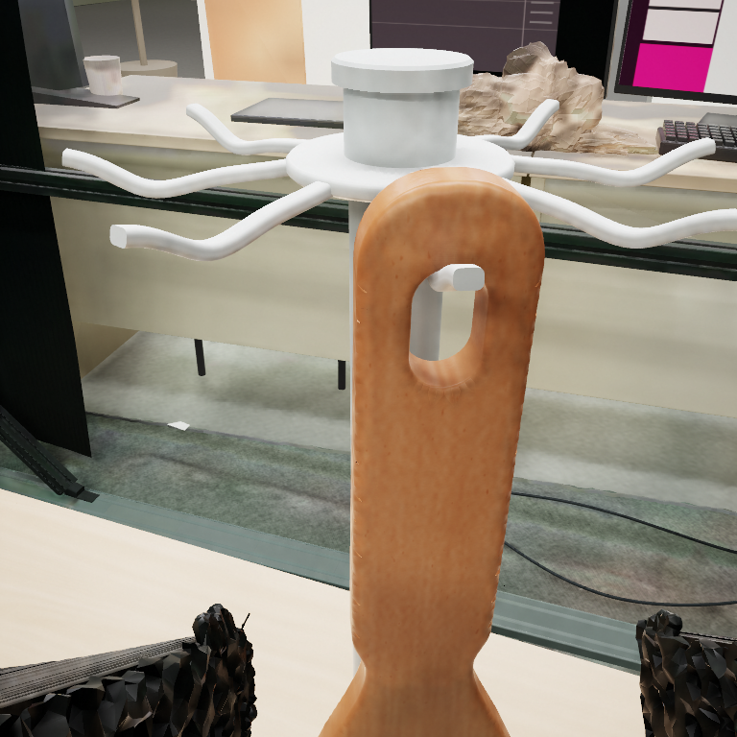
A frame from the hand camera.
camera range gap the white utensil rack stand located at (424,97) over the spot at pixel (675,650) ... 3.7 centimetres.
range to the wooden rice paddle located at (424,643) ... 13.5 centimetres.
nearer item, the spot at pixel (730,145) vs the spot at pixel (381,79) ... The spot at pixel (381,79).
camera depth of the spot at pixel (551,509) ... 156.5 centimetres.
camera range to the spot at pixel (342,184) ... 11.8 centimetres.
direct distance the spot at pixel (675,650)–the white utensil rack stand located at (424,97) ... 8.8 centimetres.
